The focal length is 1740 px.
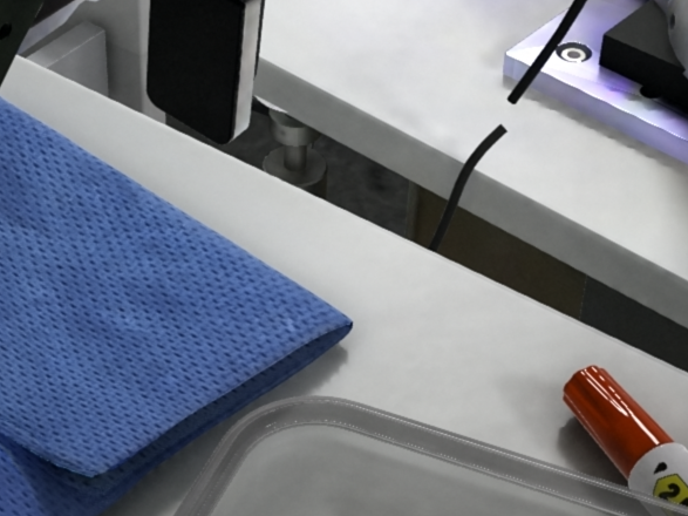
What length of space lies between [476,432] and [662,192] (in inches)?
14.32

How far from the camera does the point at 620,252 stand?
81.4cm

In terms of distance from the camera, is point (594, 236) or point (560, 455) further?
point (594, 236)

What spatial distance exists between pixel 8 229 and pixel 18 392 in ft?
0.254

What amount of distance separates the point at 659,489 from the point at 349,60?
1.567 ft

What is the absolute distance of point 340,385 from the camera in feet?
1.707

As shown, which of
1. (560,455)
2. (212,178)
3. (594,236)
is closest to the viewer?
(560,455)

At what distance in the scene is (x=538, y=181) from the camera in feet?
2.773

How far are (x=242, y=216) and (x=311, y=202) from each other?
0.081 ft

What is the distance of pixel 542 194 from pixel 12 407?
400 millimetres

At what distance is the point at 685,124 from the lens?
86.5 centimetres

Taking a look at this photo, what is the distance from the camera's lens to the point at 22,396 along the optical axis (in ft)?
1.631

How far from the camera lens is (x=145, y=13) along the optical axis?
0.878 meters

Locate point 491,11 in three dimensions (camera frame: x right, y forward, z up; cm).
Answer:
(8.0, 95.7, 13.4)

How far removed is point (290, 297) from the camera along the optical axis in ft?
1.743

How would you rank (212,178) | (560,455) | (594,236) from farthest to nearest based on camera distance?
(594,236) > (212,178) > (560,455)

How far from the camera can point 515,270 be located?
3.623ft

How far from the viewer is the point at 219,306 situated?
52.3 cm

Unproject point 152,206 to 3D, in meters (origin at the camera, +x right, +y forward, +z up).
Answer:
(-0.062, 0.563, 0.017)

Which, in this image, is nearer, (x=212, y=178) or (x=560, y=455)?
(x=560, y=455)

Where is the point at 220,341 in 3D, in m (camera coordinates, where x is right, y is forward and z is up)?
(-0.036, 0.511, -0.025)

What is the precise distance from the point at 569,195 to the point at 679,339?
102 mm
